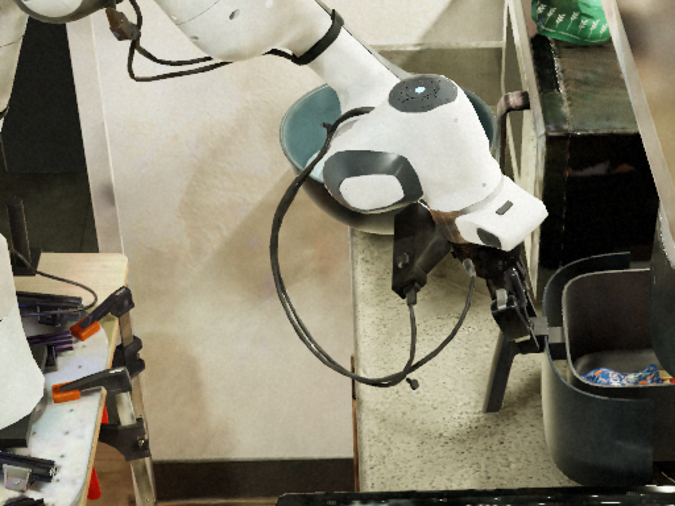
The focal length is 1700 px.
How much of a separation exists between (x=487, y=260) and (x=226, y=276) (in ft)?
3.320

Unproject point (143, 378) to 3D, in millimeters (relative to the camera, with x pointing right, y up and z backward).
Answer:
(-335, -217, -2939)

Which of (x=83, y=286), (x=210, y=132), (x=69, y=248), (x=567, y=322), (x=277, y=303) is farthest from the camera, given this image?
(x=69, y=248)

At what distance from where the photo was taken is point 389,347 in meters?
2.140

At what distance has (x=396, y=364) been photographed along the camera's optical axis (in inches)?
83.23

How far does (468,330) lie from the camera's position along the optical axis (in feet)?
7.092

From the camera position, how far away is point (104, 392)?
216.0 centimetres

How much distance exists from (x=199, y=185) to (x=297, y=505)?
93.4cm

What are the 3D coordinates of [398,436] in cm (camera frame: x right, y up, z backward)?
(7.2, -21.7, -201.3)

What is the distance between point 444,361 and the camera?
6.940 feet

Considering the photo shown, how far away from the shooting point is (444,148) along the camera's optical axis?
175.1 centimetres

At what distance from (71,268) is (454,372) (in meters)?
0.580

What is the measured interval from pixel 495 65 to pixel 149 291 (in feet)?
2.316

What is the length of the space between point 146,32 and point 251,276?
486mm

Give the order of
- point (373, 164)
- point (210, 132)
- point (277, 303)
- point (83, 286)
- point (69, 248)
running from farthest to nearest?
point (69, 248) → point (277, 303) → point (210, 132) → point (83, 286) → point (373, 164)

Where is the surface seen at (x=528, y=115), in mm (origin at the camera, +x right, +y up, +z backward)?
(239, 173, -2138)

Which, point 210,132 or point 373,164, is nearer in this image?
point 373,164

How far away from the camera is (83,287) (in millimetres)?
2267

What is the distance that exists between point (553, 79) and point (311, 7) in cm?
43.0

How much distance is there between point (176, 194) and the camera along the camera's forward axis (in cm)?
269.1

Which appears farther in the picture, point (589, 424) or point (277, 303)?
point (277, 303)

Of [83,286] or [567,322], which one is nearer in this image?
[567,322]

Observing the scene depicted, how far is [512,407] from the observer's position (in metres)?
2.047
